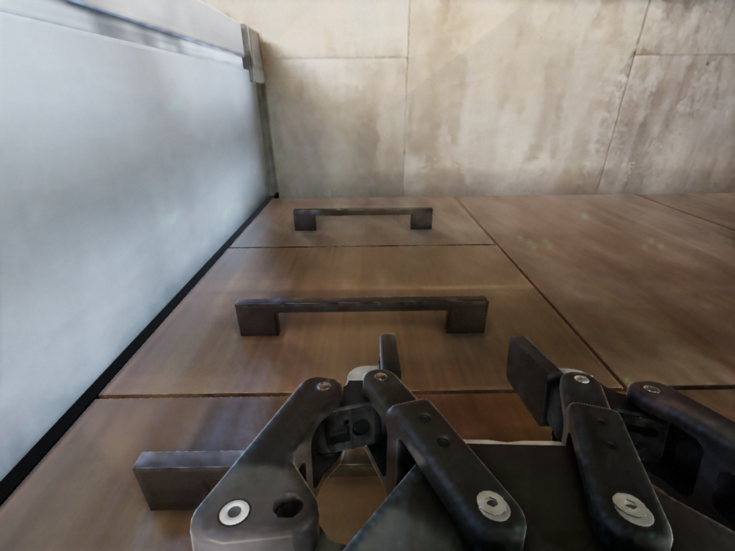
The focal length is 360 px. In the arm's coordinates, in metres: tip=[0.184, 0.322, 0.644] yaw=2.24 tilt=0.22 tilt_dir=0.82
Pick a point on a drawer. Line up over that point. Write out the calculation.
Drawer: pixel (459, 231)
Spot straight below the gripper: (381, 147)
Offset right in the picture ≈ 0.112 m
Offset up in the picture ≈ -0.087 m
Picture right, in the arm's axes = (cos(yaw), sin(yaw)) = (cos(2.24), sin(2.24)) = (-0.620, 0.784)
Picture up, in the arm's axes = (-sin(yaw), cos(yaw)) = (-0.784, -0.620)
Move = offset right × picture right + offset up × picture up = 0.112 × (-0.620, 0.784) + (-0.087) × (-0.784, -0.620) = (-0.001, 0.142) m
Target = tip + move = (0.184, 0.322) + (-0.001, 0.142) = (0.183, 0.464) m
Length of the move = √((-0.001)² + 0.142²) = 0.142 m
Lined up before the move (within 0.02 m)? 0.142 ≥ 0.02, so no
